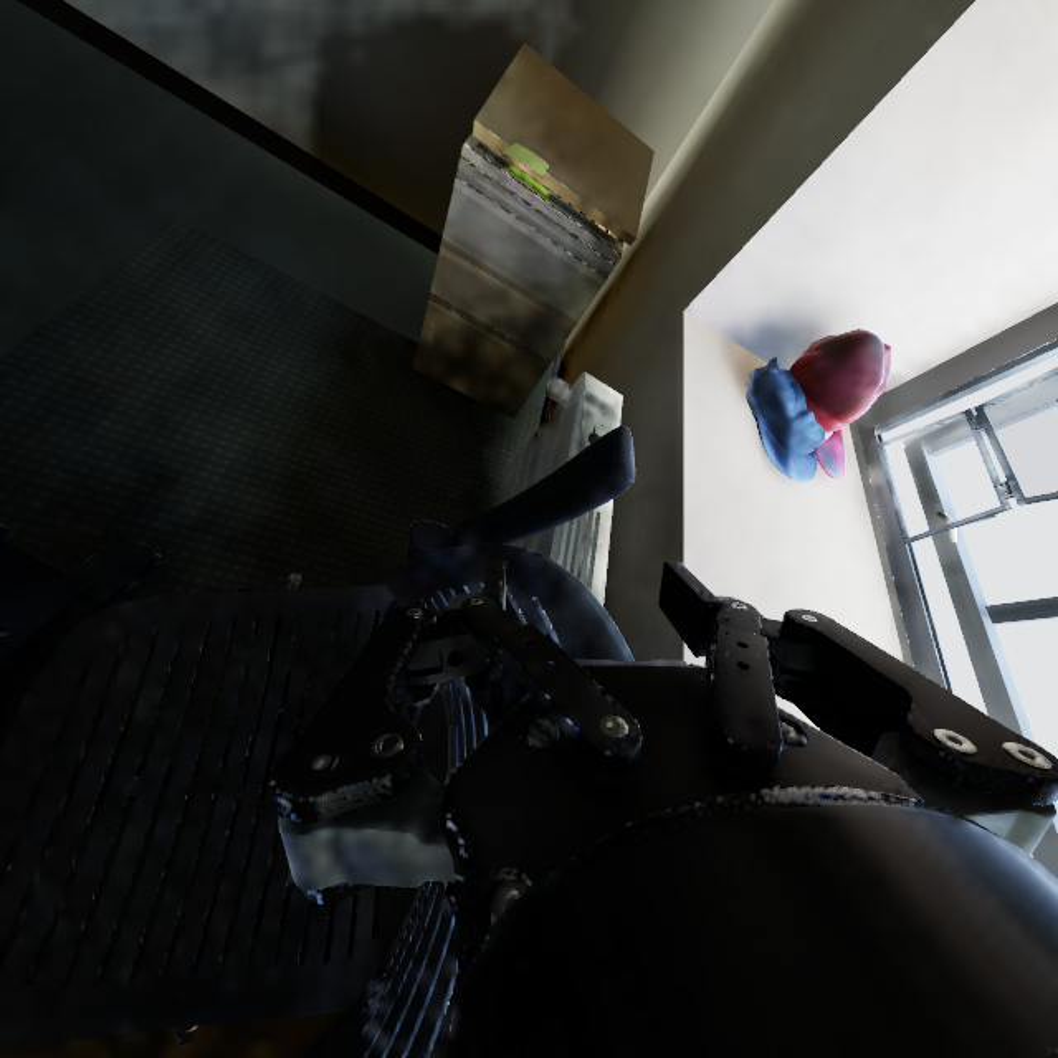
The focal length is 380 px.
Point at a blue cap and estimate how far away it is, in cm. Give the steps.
Position in the image: (794, 458)
Edge pixels: (754, 368), (814, 475)
Apparent size = √((814 - 754)² + (475 - 368)²) = 123 px
Real size ≈ 23.5 cm
Depth = focal length × real size / apparent size = 380 × 23.5 / 123 = 72.6 cm
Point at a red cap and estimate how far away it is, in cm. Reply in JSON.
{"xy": [840, 392], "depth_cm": 63.9}
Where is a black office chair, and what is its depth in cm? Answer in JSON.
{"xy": [371, 957], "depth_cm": 44.5}
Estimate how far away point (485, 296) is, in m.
1.007
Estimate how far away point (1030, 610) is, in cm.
65.9
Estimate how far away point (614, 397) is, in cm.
84.0
